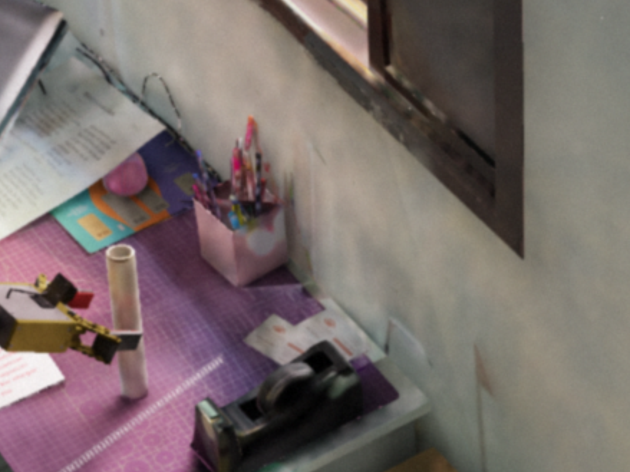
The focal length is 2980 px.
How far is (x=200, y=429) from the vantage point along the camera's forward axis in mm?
3497

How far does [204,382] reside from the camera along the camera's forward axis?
3626 millimetres

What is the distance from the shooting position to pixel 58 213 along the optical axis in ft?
12.666

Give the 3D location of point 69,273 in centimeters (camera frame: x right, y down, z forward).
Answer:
(-31.1, 4.7, 378.1)

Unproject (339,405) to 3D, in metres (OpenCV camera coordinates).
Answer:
(0.029, 0.200, 3.528)

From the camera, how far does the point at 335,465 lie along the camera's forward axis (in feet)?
11.763

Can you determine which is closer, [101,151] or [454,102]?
[454,102]

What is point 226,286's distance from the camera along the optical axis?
3.749 metres

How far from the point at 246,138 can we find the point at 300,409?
0.400 m

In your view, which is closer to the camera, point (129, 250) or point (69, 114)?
point (129, 250)

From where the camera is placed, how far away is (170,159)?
3927mm

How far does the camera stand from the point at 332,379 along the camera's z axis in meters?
3.508

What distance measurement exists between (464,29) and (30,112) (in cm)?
98.4

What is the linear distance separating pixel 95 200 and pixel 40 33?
9.20 inches

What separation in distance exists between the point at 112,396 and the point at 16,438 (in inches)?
5.08

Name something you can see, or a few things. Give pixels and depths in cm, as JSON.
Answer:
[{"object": "white printed card", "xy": [336, 333], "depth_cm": 367.3}, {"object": "pink pen holder", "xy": [237, 248], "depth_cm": 369.7}, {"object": "black tape dispenser", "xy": [333, 393], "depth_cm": 350.9}]

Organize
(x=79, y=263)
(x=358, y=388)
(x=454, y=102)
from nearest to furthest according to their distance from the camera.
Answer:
(x=454, y=102)
(x=358, y=388)
(x=79, y=263)

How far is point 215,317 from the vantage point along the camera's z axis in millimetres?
3708
